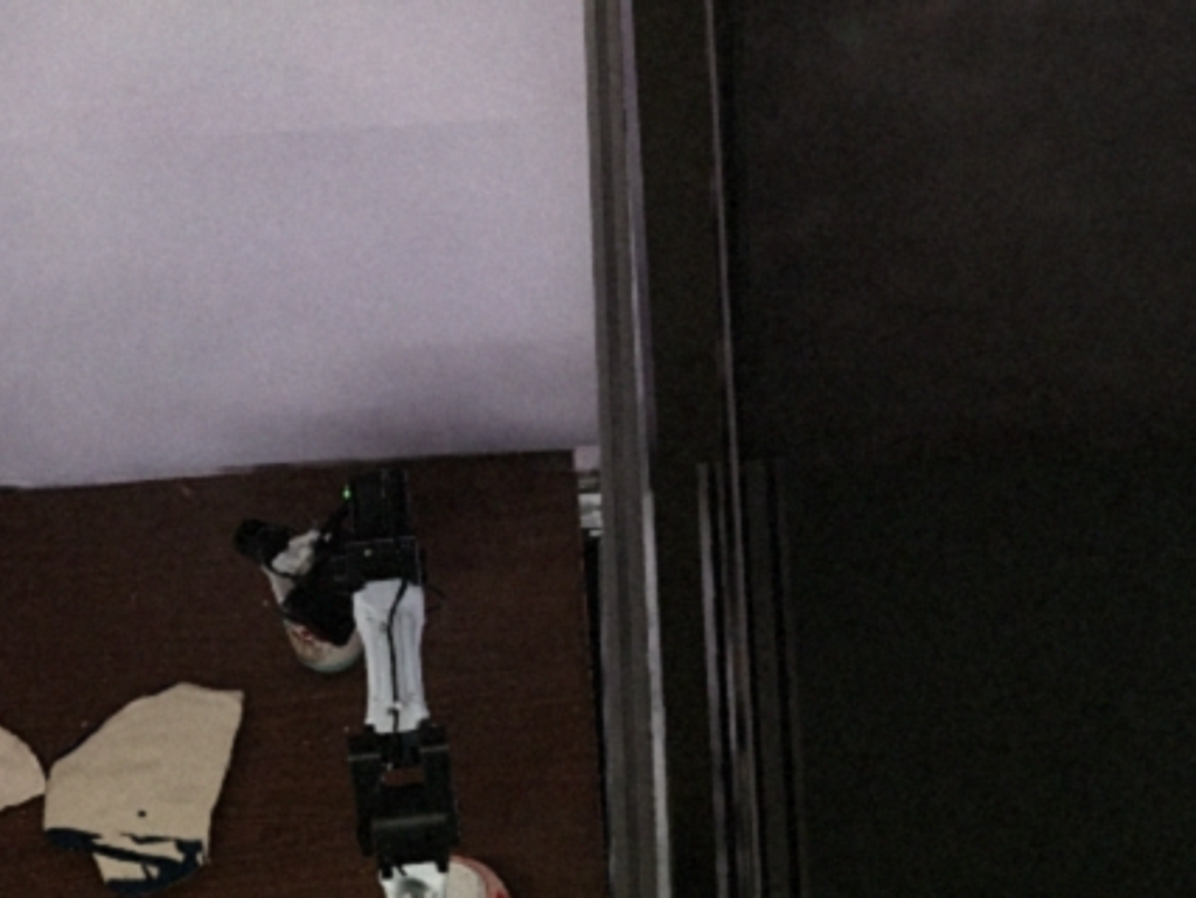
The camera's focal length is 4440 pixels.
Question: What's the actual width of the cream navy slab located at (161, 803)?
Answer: Edge to edge, the cream navy slab located at (161, 803) spans 0.17 metres.

